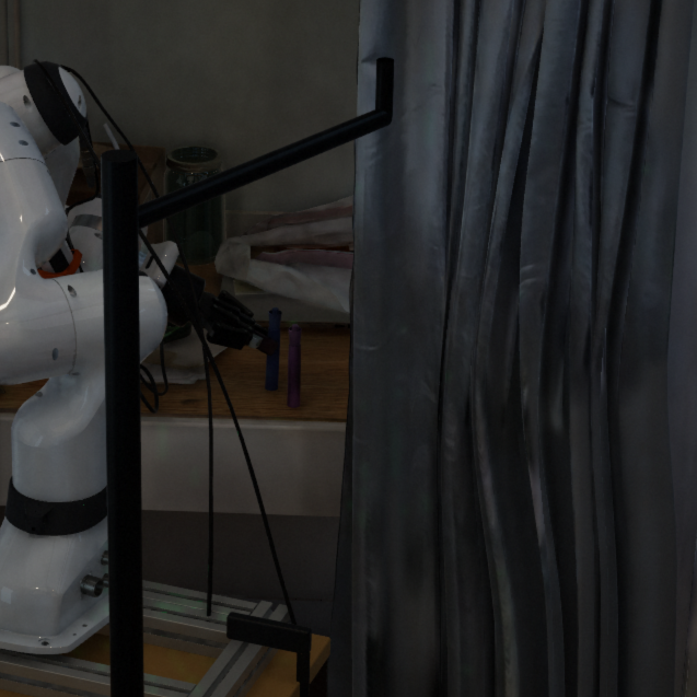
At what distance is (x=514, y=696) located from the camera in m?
3.45

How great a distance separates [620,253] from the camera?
10.977 feet

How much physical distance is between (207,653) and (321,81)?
125.4 centimetres

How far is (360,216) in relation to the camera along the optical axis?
3.26 m

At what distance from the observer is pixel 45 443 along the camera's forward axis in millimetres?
3004

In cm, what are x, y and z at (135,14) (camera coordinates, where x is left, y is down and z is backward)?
(32.3, -50.6, -405.5)

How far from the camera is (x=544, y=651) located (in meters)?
3.52

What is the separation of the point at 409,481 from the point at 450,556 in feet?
0.36

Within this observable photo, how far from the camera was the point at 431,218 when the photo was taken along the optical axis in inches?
127.96

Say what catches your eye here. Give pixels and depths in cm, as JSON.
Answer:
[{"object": "purple marker", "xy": [292, 379], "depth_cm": 365.1}]

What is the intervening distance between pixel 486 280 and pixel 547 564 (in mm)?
392

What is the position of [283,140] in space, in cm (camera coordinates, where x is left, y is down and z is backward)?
(10.0, -32.1, -413.3)

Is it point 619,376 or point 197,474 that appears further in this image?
point 197,474

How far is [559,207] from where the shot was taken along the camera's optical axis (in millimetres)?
3313

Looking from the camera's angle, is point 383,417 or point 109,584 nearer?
point 109,584

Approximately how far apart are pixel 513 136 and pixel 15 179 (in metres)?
0.60

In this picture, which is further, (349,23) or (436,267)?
(349,23)

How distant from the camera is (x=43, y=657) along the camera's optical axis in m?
3.02
